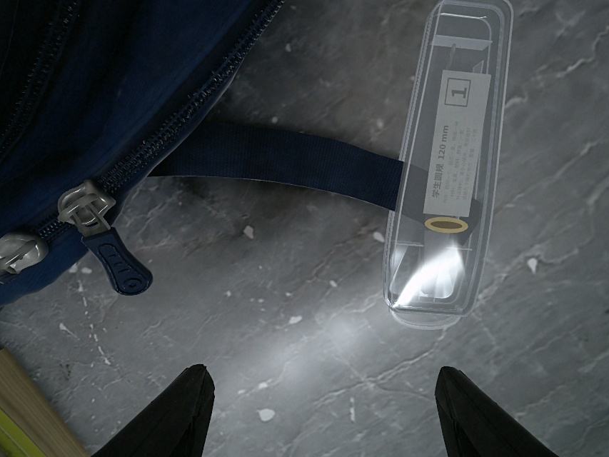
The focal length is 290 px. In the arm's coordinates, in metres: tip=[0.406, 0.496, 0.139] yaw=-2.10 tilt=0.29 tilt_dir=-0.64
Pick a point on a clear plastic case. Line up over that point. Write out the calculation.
Clear plastic case: pixel (453, 87)
Going straight down, the gripper lands at: (319, 310)
Offset right in the picture ≈ 0.053 m
Offset up in the picture ≈ 0.101 m
Picture right, in the arm's axes = (cos(yaw), sin(yaw)) = (cos(-2.10), sin(-2.10)) = (-0.505, -0.863)
Picture up, in the arm's axes = (-sin(yaw), cos(yaw)) = (0.863, -0.505)
Move = offset right × picture right + offset up × picture up = 0.053 × (-0.505, -0.863) + 0.101 × (0.863, -0.505) = (0.060, -0.097) m
Target = tip + move = (0.406, 0.496) + (0.060, -0.097) = (0.466, 0.399) m
Distance to move = √(0.060² + (-0.097)²) = 0.114 m
Lined up before the move (within 0.02 m)? 0.114 ≥ 0.02, so no
